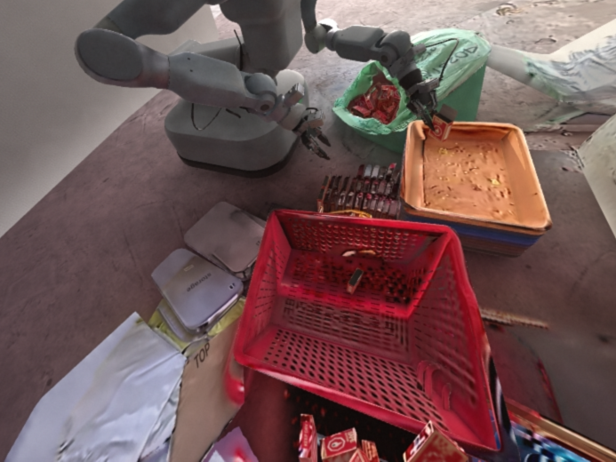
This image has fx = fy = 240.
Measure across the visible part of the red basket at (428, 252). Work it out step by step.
True size ≈ 47.6 cm
Opposite edges: (364, 412), (439, 224)
Size in the image = √((439 − 364)² + (412 − 224)²) = 202 px
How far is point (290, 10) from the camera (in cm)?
72.5
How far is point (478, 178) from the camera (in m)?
0.78
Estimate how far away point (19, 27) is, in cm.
113.0
